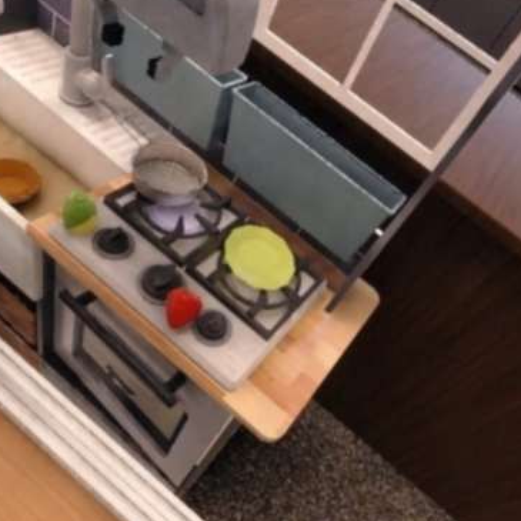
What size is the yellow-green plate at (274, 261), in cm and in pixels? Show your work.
True span ≈ 9.5 cm
Edge pixels: (228, 237), (291, 277)
Span in pixels = √((291 - 228)² + (277 - 237)²) = 75 px
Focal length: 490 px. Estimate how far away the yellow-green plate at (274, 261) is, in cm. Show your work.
Depth = focal length × true span / span in pixels = 490 × 9.5 / 75 = 62.1 cm
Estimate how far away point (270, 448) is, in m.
1.076
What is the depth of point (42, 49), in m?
0.774
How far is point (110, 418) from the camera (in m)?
0.814
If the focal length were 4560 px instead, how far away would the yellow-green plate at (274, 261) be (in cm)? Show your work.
Depth = focal length × true span / span in pixels = 4560 × 9.5 / 75 = 577.6 cm
